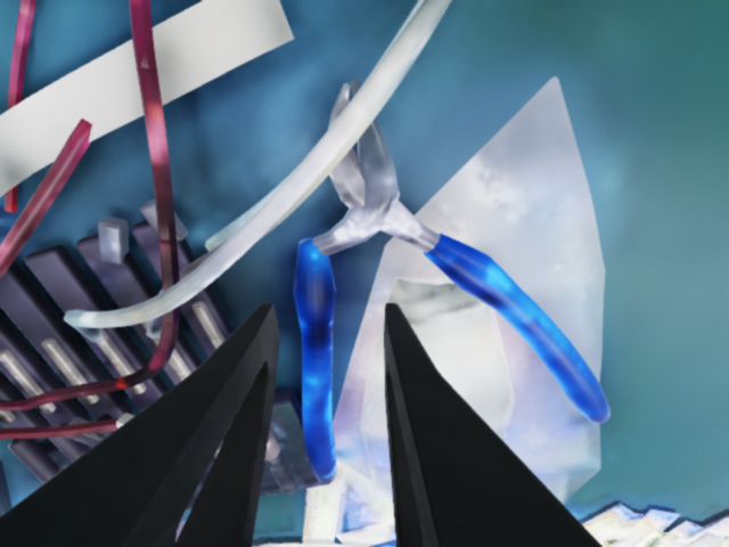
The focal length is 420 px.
(1) Does the direction the gripper faces take it within 4.2 cm of the red wire at (x=24, y=23)? True or false?
Solution: false
(2) Given the gripper's current pointing direction, how far ahead of the fingertips is pixel (x=134, y=268)?
Solution: around 1.1 cm
(3) Depth estimate for the red wire at (x=24, y=23), please.
Solution: around 8.9 cm
(4) Can you tell me the distance from the gripper's fingers to pixel (x=17, y=274)?
Solution: around 8.9 cm
(5) How far forward, along the gripper's axis, is pixel (x=220, y=62) from the tips of the jaws?
Solution: around 1.7 cm
(6) Estimate the left/right move needed to align the gripper with pixel (x=134, y=268).
Solution: 5.5 cm left
(7) Before grasping pixel (x=220, y=62), does the gripper need to go left? True or false?
Solution: true
